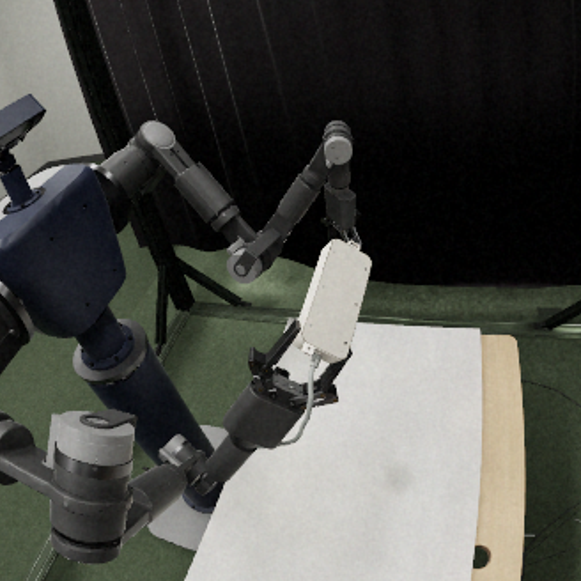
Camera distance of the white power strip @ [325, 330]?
534 millimeters
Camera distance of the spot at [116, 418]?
390 millimeters
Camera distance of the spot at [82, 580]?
1193 millimeters
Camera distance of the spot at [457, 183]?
1636 millimeters
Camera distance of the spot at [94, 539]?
328 millimeters
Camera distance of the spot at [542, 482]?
1217 millimeters
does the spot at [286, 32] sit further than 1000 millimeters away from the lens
yes
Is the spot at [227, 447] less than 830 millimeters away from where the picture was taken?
yes
